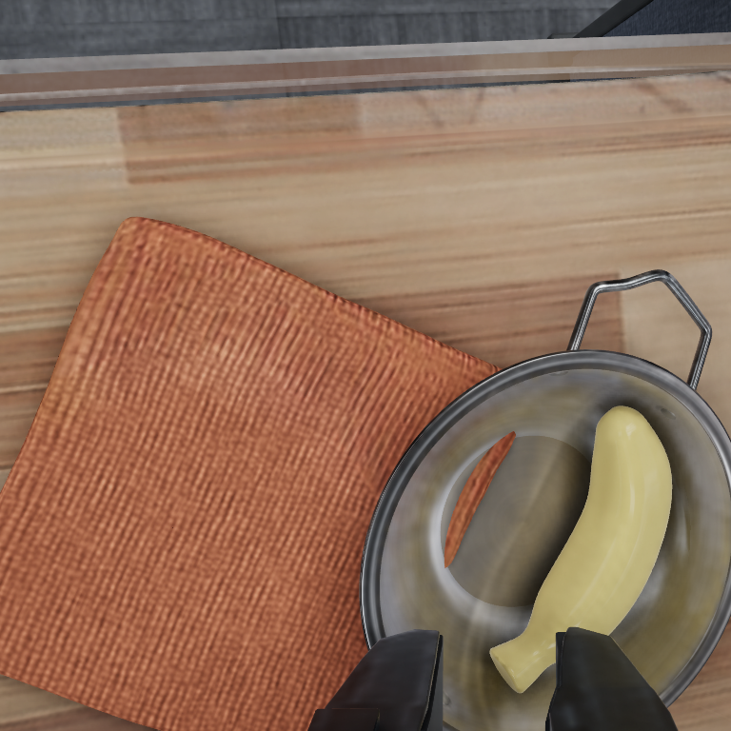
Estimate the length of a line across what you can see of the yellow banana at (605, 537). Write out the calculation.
True span ≈ 6.6 cm
Endpoints: (540, 674), (655, 433)
Apparent span = √((655 − 540)² + (674 − 433)²) = 267 px
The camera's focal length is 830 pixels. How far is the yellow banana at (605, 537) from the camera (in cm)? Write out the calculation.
Distance = focal length × true span ÷ apparent span = 830 × 6.6 ÷ 267 = 20.5 cm
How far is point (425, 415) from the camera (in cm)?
20.3
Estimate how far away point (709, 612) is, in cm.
20.9
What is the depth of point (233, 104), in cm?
19.1
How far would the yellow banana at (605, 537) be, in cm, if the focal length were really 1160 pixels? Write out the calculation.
Distance = focal length × true span ÷ apparent span = 1160 × 6.6 ÷ 267 = 28.7 cm
